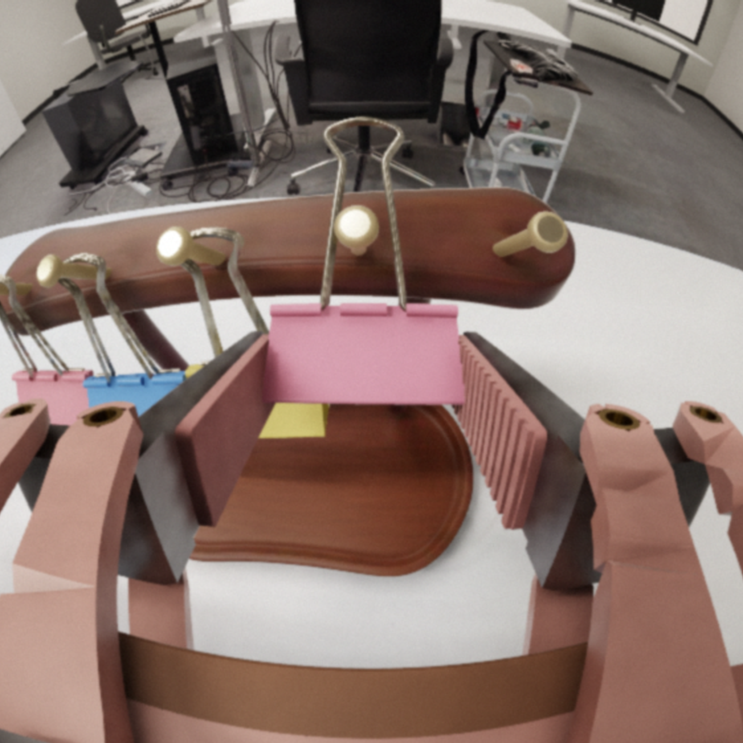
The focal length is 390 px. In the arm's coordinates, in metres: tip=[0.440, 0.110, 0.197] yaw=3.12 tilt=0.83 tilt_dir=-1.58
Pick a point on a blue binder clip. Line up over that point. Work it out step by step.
Blue binder clip: at (141, 390)
Where the gripper would land: (366, 481)
Gap right in the image ≈ -0.086 m
Gap up in the image ≈ 0.003 m
Image right, in the arm's axes = (cos(yaw), sin(yaw)) = (cos(3.12), sin(3.12)) = (-1.000, 0.022)
Image up, in the arm's axes = (-sin(yaw), cos(yaw)) = (-0.022, -1.000)
Move = gap right × image right + gap up × image up = -0.086 × (-1.000, 0.022) + 0.003 × (-0.022, -1.000) = (0.086, -0.005) m
Goal = tip + move = (0.440, 0.110) + (0.086, -0.005) = (0.526, 0.105) m
Distance to move = √(0.086² + (-0.005)²) = 0.086 m
Lined up before moving (within 0.02 m)? 0.086 ≥ 0.02, so no
